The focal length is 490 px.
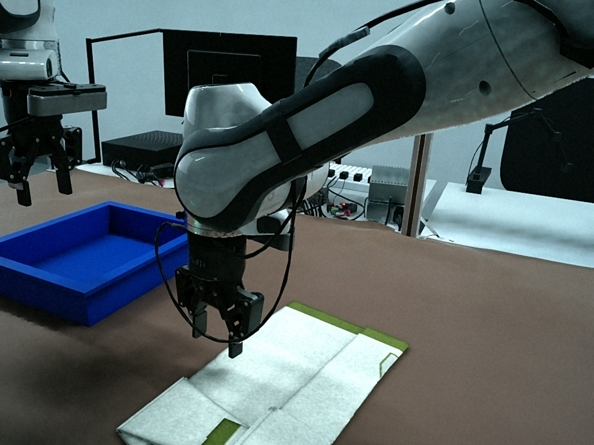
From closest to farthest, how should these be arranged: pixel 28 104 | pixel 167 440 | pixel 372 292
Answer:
1. pixel 167 440
2. pixel 28 104
3. pixel 372 292

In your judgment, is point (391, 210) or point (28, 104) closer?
point (28, 104)

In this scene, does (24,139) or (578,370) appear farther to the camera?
(578,370)

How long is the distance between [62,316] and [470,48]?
0.729m

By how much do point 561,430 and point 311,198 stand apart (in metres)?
0.861

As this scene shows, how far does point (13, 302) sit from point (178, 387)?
0.388 meters

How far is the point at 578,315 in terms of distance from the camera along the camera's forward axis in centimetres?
90.7

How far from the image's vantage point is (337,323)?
2.712 feet

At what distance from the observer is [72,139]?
2.531 feet

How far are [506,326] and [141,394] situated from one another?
60.9 centimetres

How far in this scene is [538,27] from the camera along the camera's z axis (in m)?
0.327

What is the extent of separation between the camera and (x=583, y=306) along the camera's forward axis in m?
0.939

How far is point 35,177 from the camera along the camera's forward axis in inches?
60.55

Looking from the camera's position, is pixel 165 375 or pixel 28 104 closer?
pixel 28 104

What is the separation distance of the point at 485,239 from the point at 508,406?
66.9 cm

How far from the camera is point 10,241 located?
0.912 metres

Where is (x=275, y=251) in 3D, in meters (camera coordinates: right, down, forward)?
(-0.048, 0.065, 1.110)

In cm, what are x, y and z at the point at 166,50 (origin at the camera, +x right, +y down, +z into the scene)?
(-51.0, -67.6, 193.5)

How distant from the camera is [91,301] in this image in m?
0.775

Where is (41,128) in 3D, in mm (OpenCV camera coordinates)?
(-371, -137, 718)

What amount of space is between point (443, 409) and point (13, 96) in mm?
713

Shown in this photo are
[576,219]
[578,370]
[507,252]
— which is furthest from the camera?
[576,219]

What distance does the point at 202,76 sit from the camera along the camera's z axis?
188.6cm
